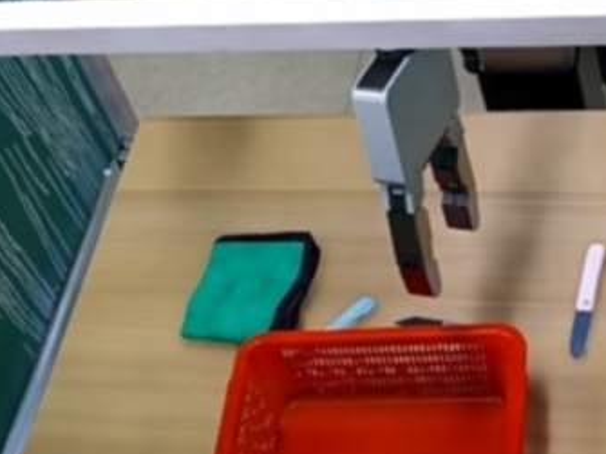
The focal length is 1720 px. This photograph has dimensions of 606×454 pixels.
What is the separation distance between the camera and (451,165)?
1.912 metres

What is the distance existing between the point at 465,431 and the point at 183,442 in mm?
358

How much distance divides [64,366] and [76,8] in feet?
3.502

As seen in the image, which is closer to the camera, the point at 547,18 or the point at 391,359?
the point at 547,18

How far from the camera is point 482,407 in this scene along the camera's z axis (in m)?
2.057

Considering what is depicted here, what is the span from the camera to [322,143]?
2.400 m

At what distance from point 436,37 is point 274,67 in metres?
2.446

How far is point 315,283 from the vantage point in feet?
7.377

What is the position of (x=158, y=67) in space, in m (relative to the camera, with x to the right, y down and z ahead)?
(-0.312, -0.343, 3.708)

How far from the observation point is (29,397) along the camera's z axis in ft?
7.620

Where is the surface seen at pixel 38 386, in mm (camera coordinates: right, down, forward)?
(-358, 216, 2330)

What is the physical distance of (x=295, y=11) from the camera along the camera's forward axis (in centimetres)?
120.8

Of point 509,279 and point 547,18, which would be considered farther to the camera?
point 509,279

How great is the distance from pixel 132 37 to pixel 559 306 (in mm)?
1003

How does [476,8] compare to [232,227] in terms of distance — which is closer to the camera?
[476,8]

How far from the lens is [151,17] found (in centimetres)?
124.5

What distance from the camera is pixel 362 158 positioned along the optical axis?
2363 mm

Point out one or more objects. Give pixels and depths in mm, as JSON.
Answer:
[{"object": "pale handled knife", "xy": [587, 283], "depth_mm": 2123}, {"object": "green cloth", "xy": [272, 284], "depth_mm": 2220}]
